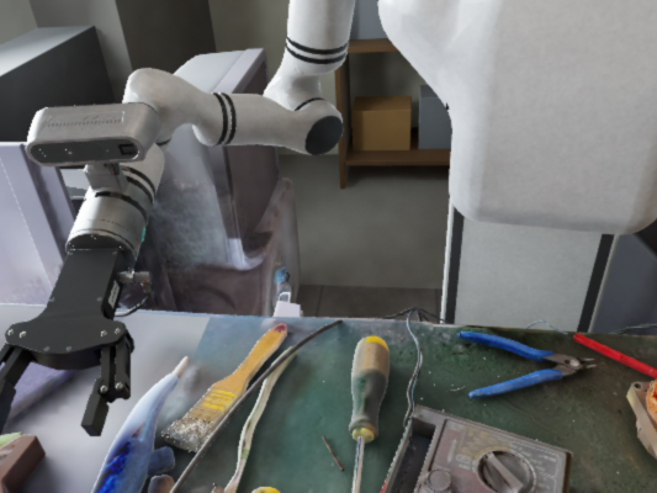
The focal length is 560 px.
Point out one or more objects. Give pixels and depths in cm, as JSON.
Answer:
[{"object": "blue flush cutters", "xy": [572, 366], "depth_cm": 56.1}, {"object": "small paint brush", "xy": [189, 435], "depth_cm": 50.0}]

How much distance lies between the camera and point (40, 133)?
1.346 feet

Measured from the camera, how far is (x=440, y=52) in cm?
52.7

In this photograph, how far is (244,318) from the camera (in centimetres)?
65.7

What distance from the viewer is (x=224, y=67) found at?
1426 mm

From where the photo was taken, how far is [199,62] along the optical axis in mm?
1505

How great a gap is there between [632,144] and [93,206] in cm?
47.4

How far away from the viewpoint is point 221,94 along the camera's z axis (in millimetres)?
621

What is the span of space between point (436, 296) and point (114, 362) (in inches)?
64.45

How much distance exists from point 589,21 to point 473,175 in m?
0.168

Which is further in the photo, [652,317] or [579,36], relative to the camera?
[652,317]

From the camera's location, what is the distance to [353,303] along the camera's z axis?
1.936 metres

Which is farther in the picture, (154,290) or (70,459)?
(154,290)

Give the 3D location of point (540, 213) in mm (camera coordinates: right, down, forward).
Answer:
(213, -33, 574)

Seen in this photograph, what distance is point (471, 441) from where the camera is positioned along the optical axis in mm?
461

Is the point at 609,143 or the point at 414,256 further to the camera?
the point at 414,256

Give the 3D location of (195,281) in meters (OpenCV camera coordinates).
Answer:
(-0.336, 0.089, 1.407)

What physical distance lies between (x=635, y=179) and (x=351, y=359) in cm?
32.2
